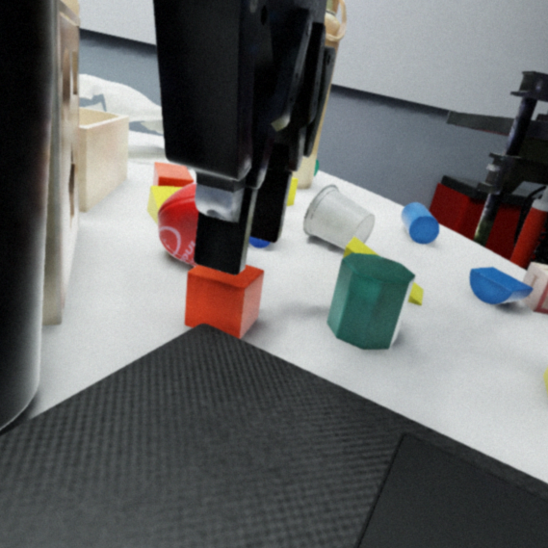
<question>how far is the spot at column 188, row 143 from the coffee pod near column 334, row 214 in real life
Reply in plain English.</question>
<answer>Roughly 22.2 cm.</answer>
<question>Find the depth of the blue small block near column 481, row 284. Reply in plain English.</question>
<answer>31.2 cm.</answer>
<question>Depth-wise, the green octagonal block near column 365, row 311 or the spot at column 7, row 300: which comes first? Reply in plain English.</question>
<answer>That's the spot at column 7, row 300.</answer>
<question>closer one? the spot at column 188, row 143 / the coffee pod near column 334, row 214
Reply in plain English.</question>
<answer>The spot at column 188, row 143 is closer.</answer>
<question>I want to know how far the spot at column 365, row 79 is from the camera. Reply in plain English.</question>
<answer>167.0 cm, roughly.</answer>
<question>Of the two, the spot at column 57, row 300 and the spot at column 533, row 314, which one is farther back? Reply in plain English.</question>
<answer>That would be the spot at column 533, row 314.</answer>
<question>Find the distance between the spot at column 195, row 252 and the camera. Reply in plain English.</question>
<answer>Around 18.6 cm.</answer>
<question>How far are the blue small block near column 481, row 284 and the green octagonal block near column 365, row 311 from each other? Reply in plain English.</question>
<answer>Estimated: 14.7 cm.</answer>
